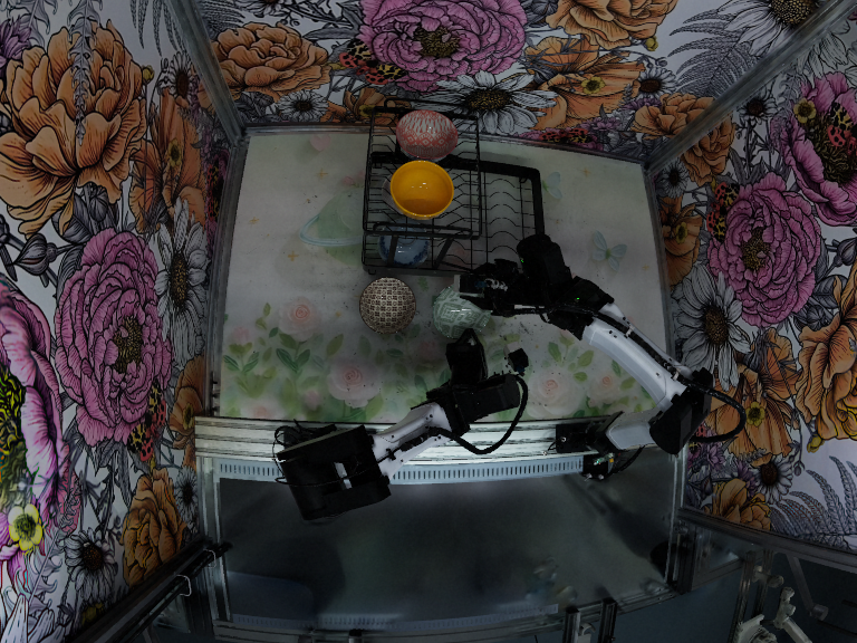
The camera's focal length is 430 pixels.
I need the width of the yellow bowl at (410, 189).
11.2 centimetres
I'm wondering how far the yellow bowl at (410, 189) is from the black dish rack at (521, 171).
36.2 centimetres
